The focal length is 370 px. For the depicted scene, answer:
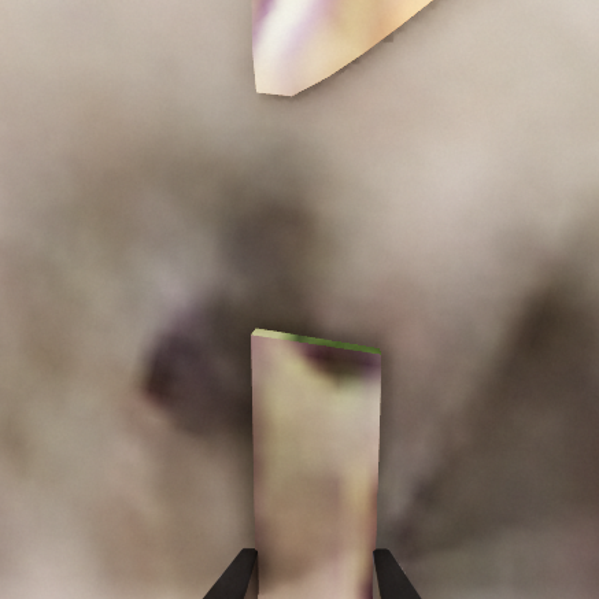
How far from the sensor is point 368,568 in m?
0.098

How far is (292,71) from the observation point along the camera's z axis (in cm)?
7.4

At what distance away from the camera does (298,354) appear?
0.089 m

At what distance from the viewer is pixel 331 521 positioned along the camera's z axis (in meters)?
0.096

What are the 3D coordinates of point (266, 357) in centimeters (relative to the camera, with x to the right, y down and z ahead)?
(-0.7, 1.2, 8.9)

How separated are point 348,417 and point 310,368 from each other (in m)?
0.015

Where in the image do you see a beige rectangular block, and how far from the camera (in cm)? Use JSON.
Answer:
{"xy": [309, 451], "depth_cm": 9.3}

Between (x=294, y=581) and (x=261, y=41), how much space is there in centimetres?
12.6

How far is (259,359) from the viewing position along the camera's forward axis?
0.090 m

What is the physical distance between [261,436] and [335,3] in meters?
0.095

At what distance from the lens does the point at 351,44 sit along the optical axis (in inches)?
2.77

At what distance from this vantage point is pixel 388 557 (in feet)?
0.307

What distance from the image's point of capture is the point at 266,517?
0.097m

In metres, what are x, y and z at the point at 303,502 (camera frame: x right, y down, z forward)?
(0.002, 0.047, 0.096)

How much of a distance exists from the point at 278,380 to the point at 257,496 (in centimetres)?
2.9
